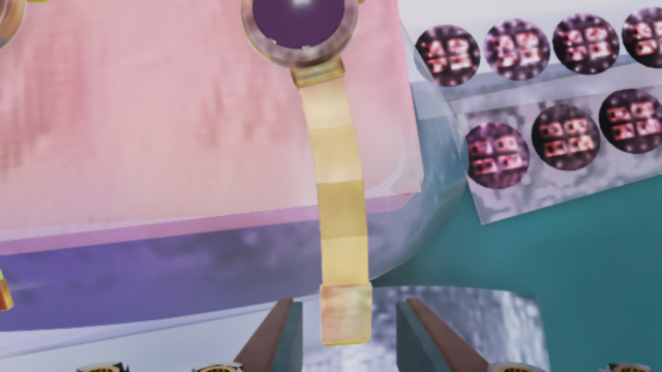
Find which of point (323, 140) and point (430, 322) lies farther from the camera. point (323, 140)
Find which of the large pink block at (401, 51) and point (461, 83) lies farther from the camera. point (461, 83)
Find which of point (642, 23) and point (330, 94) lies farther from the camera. point (642, 23)
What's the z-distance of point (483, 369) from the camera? 8.4cm
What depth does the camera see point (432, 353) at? 9.4cm
